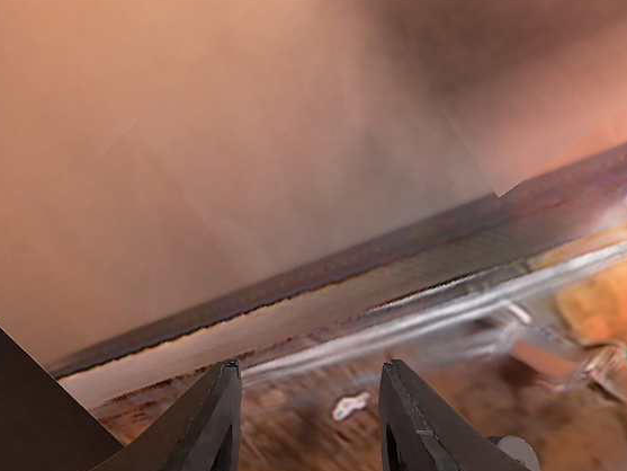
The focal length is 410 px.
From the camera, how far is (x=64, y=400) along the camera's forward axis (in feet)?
3.332

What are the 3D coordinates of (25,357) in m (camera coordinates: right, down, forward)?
(-0.726, 0.310, 0.985)

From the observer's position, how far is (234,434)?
0.086 m

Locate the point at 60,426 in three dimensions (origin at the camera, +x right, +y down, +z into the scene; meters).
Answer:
(-0.675, 0.510, 1.035)

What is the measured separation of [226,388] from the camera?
0.079m

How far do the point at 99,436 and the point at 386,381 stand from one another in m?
1.234

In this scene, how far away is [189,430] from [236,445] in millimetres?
32

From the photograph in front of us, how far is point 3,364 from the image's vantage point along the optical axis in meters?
0.989

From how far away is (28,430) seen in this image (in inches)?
40.85

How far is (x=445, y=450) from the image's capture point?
0.184 ft

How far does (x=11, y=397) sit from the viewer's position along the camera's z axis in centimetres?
101.2

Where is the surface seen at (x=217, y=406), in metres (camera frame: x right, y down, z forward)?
(-0.017, 0.031, 0.071)

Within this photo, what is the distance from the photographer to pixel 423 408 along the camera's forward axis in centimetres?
6.9

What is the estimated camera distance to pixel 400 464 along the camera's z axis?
8.0 centimetres
